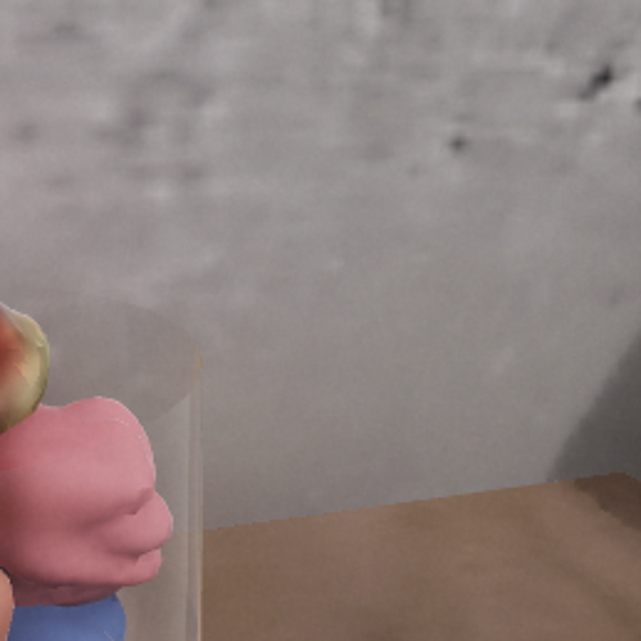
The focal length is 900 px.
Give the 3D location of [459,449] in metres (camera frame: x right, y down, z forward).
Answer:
(0.046, 0.046, 0.329)

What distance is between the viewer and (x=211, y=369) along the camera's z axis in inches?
11.12

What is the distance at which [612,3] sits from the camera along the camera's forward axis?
303 mm

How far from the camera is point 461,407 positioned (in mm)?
324

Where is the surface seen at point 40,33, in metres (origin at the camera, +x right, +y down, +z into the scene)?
(-0.074, -0.076, 0.236)

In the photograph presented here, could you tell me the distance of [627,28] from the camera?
308 mm

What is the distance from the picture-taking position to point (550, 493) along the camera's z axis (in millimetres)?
329

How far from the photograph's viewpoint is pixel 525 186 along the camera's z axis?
0.309 metres

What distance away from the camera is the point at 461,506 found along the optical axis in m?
0.316

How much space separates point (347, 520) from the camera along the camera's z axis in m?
0.299

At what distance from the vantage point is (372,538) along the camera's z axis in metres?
0.290

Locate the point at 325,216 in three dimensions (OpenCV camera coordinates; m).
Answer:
(0.000, -0.031, 0.284)
